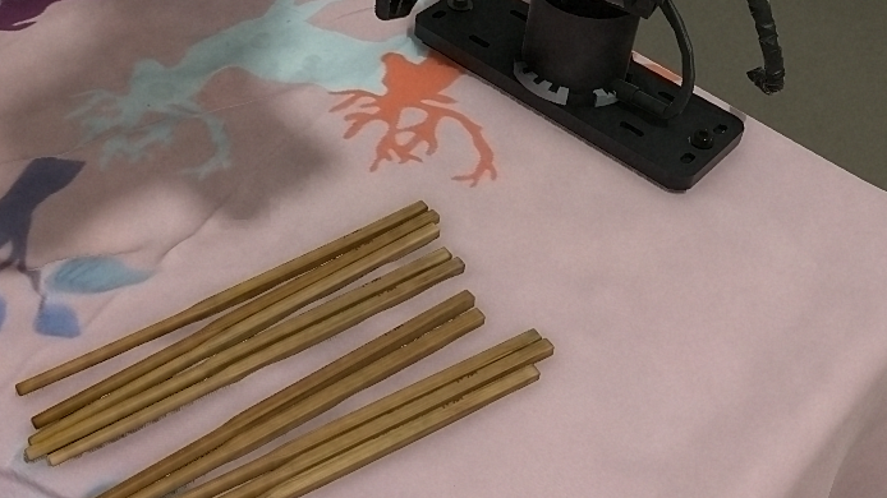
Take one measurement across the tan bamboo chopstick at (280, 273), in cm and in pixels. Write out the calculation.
Actual span ≈ 21.0 cm
Edges: (18, 393), (427, 207)
Span in the image = √((427 − 18)² + (393 − 207)²) = 449 px
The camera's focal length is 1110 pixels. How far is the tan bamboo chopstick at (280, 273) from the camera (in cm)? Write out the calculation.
Depth = focal length × actual span ÷ span in the image = 1110 × 21.0 ÷ 449 = 51.9 cm
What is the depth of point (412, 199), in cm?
58.0
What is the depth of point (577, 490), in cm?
45.5
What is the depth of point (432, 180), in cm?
59.1
